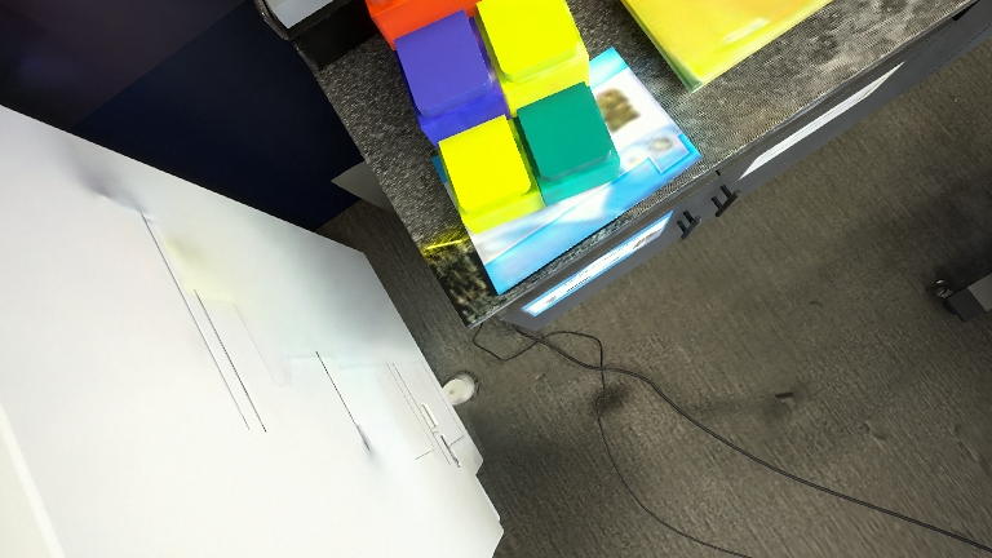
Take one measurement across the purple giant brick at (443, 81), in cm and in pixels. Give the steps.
Actual span ≈ 9.5 cm
Edge pixels: (409, 94), (491, 63)
Span in pixels = √((491 − 409)² + (94 − 63)²) = 88 px
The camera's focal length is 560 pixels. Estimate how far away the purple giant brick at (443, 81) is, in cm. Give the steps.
Depth = focal length × actual span / span in pixels = 560 × 9.5 / 88 = 60.5 cm
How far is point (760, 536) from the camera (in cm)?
141.0
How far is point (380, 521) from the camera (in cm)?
83.8
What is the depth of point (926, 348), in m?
1.396
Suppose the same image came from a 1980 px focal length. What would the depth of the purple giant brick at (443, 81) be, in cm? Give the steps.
Depth = focal length × actual span / span in pixels = 1980 × 9.5 / 88 = 213.8 cm
